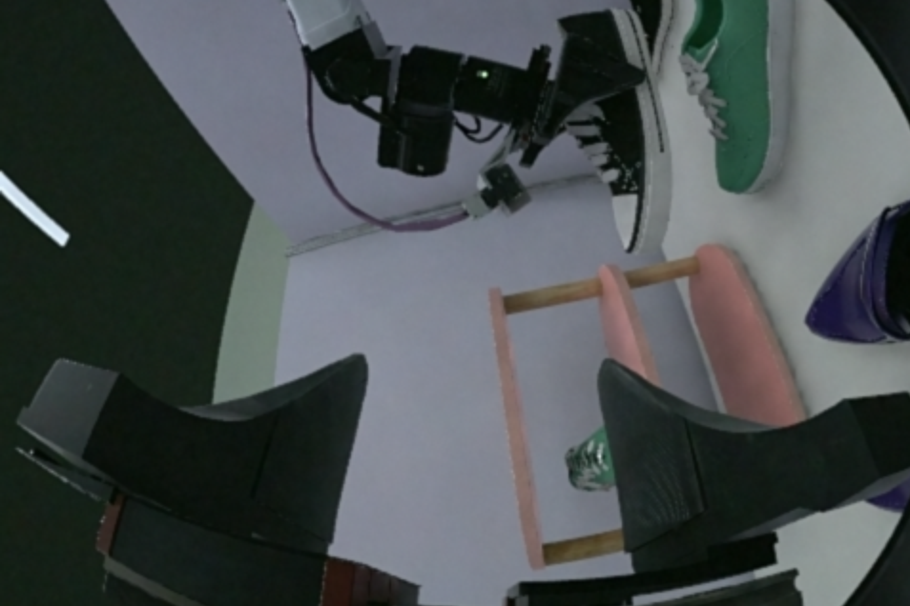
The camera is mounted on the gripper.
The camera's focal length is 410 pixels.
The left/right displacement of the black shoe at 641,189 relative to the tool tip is 13 cm right.
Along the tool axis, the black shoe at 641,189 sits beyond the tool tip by 21 cm.
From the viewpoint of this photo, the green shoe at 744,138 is 34 cm away.
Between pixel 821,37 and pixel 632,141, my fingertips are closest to pixel 632,141.
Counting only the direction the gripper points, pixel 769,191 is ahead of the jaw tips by 28 cm.
